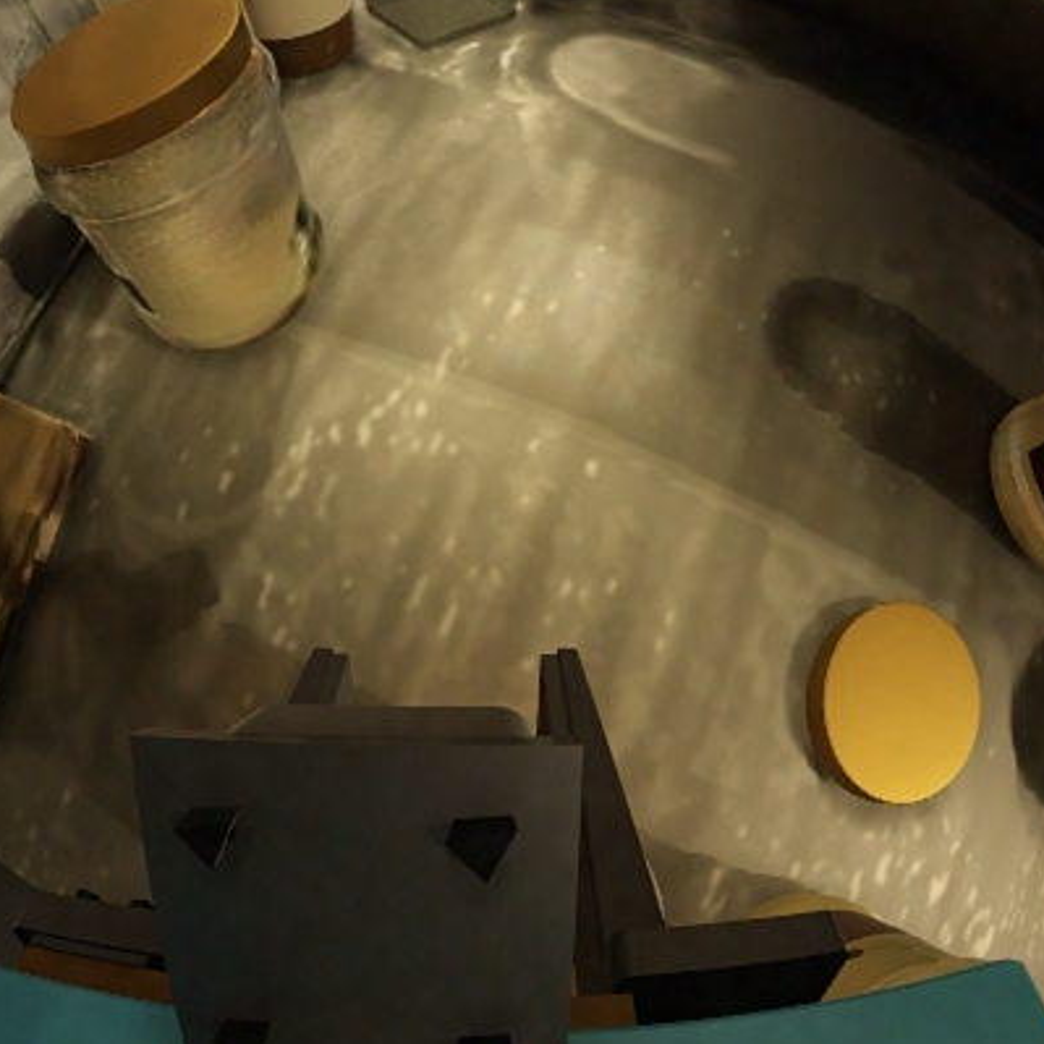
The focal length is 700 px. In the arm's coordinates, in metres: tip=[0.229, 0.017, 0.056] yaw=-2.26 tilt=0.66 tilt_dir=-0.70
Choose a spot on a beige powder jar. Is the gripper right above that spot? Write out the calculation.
Beige powder jar: at (202, 242)
Going straight down, the gripper lands at: (465, 711)
Gap right in the image ≈ -0.101 m
Gap up in the image ≈ 0.172 m
Image right, in the arm's axes = (cos(yaw), sin(yaw)) = (cos(-2.26), sin(-2.26)) = (-0.636, -0.772)
Image up, in the arm's axes = (-sin(yaw), cos(yaw)) = (0.772, -0.636)
Move = gap right × image right + gap up × image up = -0.101 × (-0.636, -0.772) + 0.172 × (0.772, -0.636) = (0.197, -0.031) m
Target = tip + move = (0.229, 0.017) + (0.197, -0.031) = (0.426, -0.014) m
Length of the move = √(0.197² + (-0.031)²) = 0.199 m
Lined up (within 0.02 m)? 0.199 ≥ 0.02, so no
